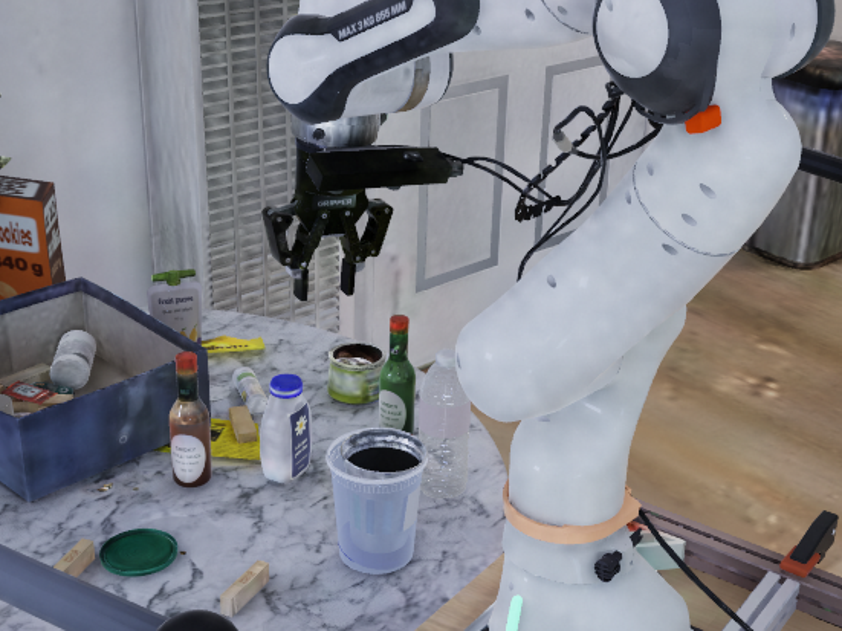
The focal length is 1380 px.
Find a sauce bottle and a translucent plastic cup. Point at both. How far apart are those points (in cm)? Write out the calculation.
Sauce bottle: at (190, 468), depth: about 172.3 cm
Translucent plastic cup: at (378, 540), depth: about 158.1 cm
Gap in the image plane: about 26.3 cm
Depth gap = 172.3 - 158.1 = 14.2 cm
Straight-line distance = sqrt(gap in the image plane^2 + depth gap^2) = sqrt(26.3^2 + 14.2^2) = 29.9 cm
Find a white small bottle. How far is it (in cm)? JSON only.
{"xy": [72, 338], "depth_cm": 195.9}
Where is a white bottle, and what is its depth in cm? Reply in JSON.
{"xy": [280, 445], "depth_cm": 172.4}
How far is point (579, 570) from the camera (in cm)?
128.1
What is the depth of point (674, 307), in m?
1.15
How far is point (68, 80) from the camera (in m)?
2.62
